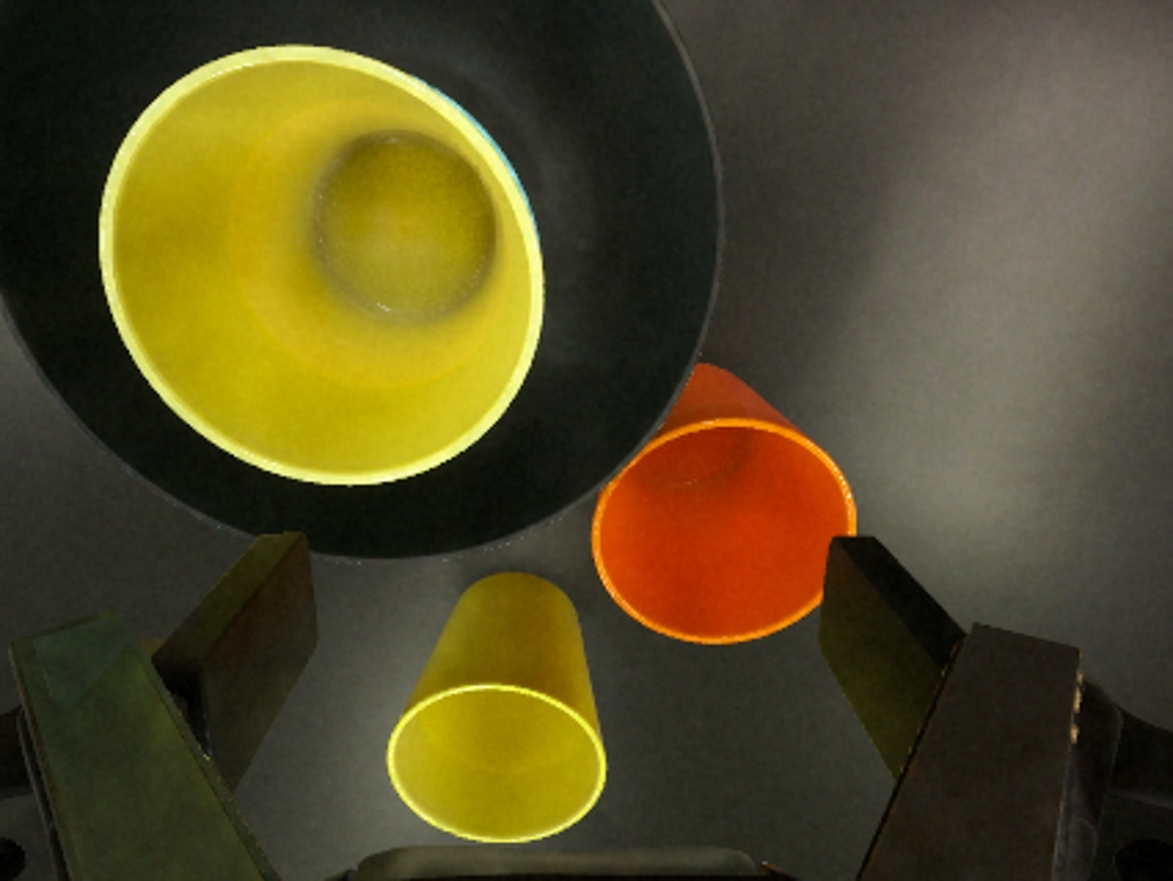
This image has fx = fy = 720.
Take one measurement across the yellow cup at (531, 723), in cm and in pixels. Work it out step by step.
True size ≈ 7.1 cm
Edges: (424, 669), (605, 760)
Size in pixels = √((605 - 424)² + (760 - 669)²) = 203 px
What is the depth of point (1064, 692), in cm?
6.4
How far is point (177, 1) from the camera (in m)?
0.177
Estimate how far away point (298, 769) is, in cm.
37.7
